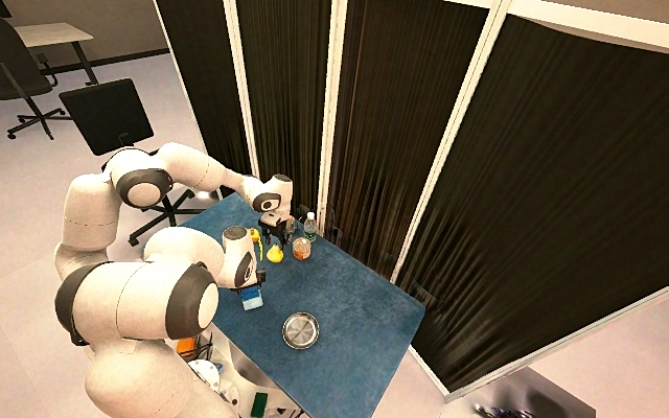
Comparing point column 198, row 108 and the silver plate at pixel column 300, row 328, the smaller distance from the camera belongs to the silver plate at pixel column 300, row 328.
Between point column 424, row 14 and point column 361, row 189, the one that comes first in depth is point column 424, row 14.
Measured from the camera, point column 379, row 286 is 48.3in away.
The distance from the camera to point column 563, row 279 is 30.9in.
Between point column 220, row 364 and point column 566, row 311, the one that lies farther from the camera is point column 220, row 364.
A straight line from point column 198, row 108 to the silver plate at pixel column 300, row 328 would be 55.4in long.
